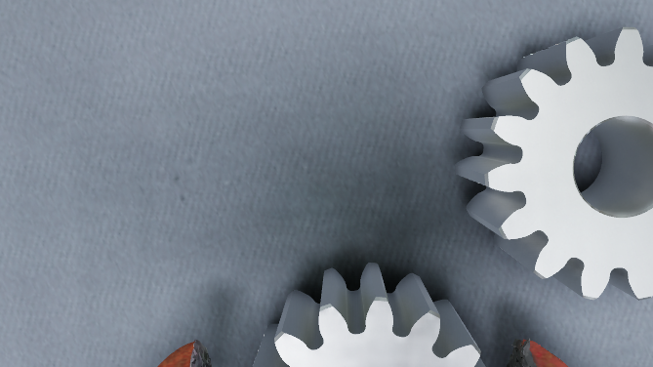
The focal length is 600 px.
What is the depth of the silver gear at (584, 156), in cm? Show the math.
Actual size ≈ 3.9 cm
Edges: (584, 40), (584, 297)
Size in the image = 297 - 40 = 257 px
Distance from the camera = focal length × actual size / size in the image = 600 × 3.9 / 257 = 9.1 cm
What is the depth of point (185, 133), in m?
0.12
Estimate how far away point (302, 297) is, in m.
0.12
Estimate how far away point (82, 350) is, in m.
0.12
